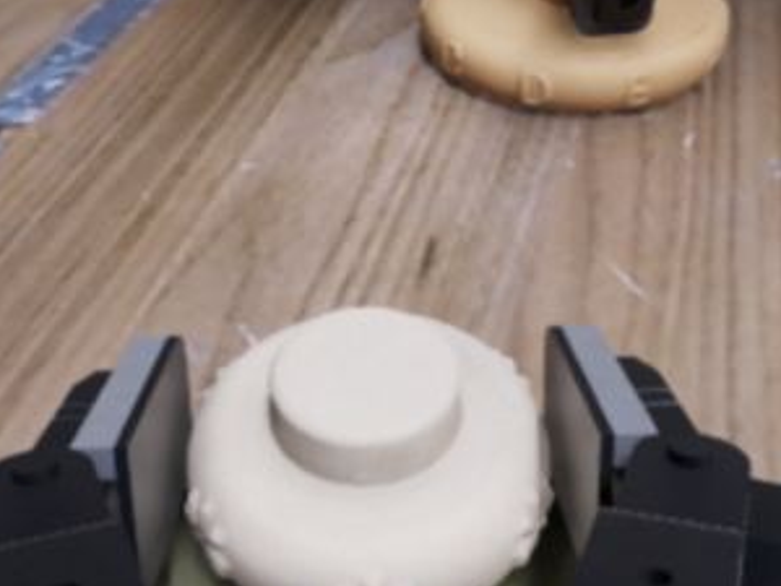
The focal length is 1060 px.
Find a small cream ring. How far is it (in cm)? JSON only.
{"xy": [378, 503], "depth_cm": 13.5}
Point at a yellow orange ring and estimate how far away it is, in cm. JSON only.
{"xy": [529, 55], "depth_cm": 29.7}
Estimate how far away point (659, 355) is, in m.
0.228
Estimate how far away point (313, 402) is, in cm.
13.7
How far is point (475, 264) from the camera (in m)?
0.253
